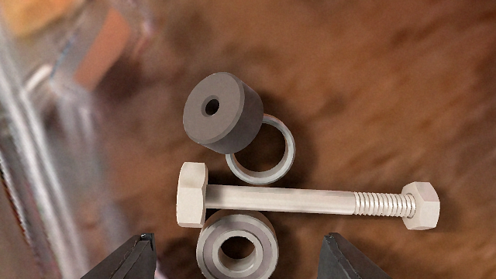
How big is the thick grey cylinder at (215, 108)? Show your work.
Physical span ≈ 1.9 cm
Edge pixels: (189, 95), (258, 130)
Apparent span = √((258 − 189)² + (130 − 95)²) = 77 px
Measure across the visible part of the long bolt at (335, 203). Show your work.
Physical span ≈ 6.3 cm
Edge pixels: (177, 193), (439, 210)
Apparent span = √((439 − 177)² + (210 − 193)²) = 263 px
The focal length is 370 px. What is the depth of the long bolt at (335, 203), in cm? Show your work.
Distance = focal length × physical span ÷ apparent span = 370 × 6.3 ÷ 263 = 8.9 cm
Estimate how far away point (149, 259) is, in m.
0.091
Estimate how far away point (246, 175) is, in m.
0.093
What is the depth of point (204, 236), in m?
0.095
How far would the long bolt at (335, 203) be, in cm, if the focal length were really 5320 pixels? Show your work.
Distance = focal length × physical span ÷ apparent span = 5320 × 6.3 ÷ 263 = 127.4 cm
